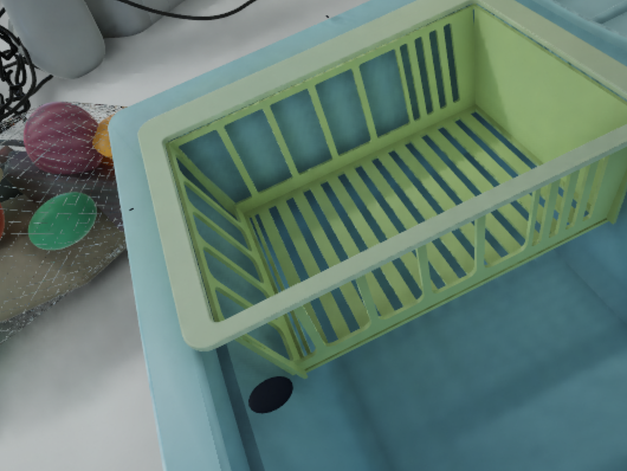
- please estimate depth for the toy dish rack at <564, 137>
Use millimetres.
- About 219 millimetres.
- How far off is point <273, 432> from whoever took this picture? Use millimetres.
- Maybe 172 millimetres.
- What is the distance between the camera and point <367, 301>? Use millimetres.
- Its depth is about 190 millimetres.
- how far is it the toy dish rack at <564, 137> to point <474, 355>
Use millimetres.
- I'd say 105 millimetres.
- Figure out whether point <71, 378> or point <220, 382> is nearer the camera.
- Point <220, 382> is closer.
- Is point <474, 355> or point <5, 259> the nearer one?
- The nearer one is point <474, 355>.
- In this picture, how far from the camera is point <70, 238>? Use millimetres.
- 297 millimetres.
